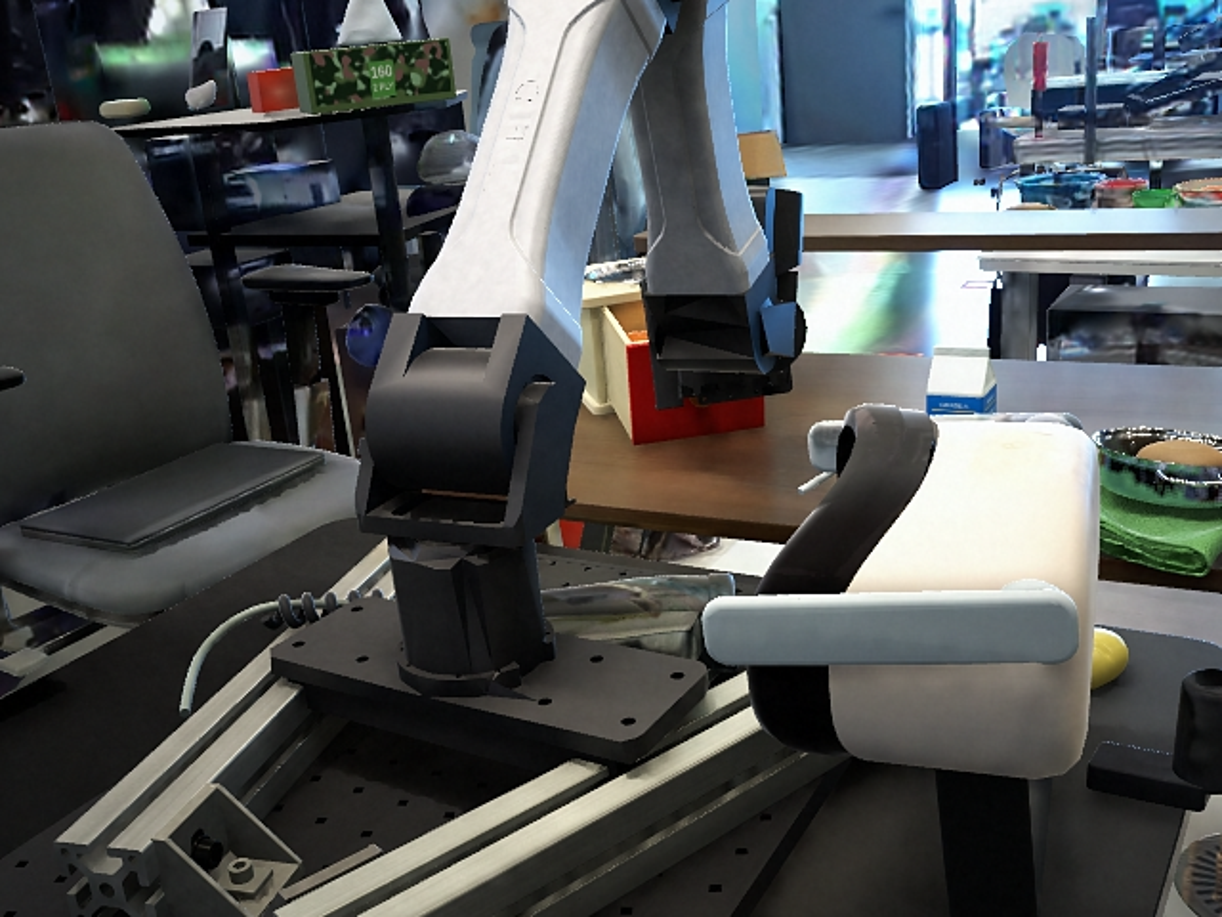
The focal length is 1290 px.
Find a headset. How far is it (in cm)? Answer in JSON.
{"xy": [863, 654], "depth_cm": 41.8}
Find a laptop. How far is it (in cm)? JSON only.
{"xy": [191, 495], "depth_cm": 175.9}
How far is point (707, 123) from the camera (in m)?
0.715
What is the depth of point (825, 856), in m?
0.526
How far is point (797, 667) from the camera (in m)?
0.434
